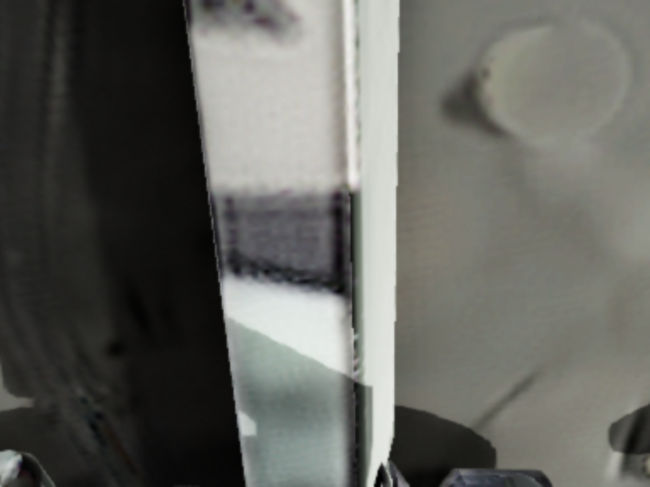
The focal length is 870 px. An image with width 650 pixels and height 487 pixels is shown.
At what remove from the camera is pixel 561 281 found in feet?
0.44

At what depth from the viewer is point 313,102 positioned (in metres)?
0.09

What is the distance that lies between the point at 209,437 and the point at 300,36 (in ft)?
0.28

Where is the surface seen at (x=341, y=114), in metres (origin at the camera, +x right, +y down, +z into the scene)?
(0.002, -0.013, 0.090)

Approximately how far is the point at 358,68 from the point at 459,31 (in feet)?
0.08

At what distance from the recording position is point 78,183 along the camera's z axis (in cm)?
11.8

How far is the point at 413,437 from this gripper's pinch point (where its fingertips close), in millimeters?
38

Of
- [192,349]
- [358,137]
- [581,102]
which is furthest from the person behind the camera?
[192,349]

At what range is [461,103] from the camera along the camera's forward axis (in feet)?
0.38

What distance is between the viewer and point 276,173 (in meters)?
0.09

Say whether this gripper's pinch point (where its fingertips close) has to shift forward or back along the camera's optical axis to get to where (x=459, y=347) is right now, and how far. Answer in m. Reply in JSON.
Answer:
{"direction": "forward", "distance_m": 0.024}

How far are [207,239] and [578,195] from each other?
2.11 inches

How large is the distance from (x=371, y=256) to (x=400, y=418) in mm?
52

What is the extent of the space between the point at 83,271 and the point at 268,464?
3.9 centimetres

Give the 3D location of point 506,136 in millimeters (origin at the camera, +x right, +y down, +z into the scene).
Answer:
(25, -15, 118)

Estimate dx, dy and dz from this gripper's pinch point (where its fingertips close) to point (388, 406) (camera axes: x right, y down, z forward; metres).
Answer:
(0.005, -0.011, 0.019)

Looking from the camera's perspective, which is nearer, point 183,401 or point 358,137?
point 358,137

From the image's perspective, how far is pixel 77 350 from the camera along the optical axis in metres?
0.14

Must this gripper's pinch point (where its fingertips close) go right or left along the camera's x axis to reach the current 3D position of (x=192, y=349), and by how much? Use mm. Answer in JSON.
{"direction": "left", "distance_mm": 26}

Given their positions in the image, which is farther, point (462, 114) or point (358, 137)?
point (462, 114)

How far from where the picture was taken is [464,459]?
156 millimetres

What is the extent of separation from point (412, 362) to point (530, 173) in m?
0.04

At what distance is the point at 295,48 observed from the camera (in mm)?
85

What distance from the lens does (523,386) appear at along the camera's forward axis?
0.15 metres

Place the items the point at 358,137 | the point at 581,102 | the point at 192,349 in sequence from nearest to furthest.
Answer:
the point at 358,137, the point at 581,102, the point at 192,349

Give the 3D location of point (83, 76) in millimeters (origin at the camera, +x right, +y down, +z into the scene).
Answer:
(-30, -21, 109)

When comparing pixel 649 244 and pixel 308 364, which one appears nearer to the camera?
pixel 308 364
